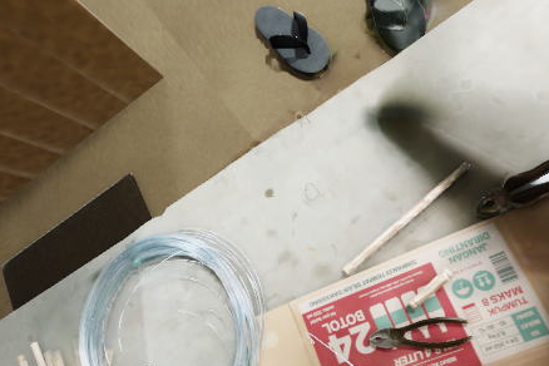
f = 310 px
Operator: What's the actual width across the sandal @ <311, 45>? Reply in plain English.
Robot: To fit around the sandal @ <311, 45>, the fingers should spread 10.2 cm.
